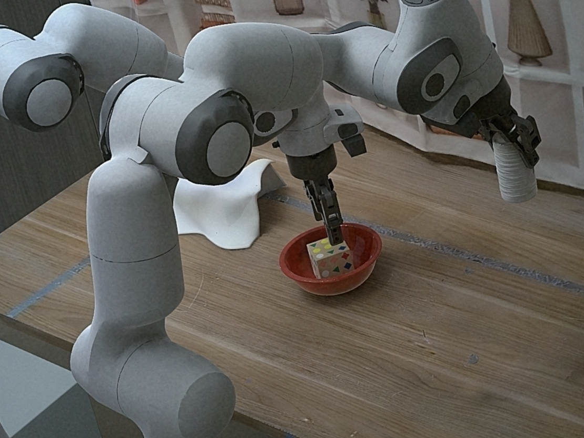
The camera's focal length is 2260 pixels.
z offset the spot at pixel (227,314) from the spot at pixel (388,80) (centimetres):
60
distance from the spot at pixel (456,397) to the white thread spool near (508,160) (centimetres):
36
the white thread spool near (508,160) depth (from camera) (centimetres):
316
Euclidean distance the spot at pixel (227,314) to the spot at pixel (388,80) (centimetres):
72
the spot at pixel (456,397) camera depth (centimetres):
325
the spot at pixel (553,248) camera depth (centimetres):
353
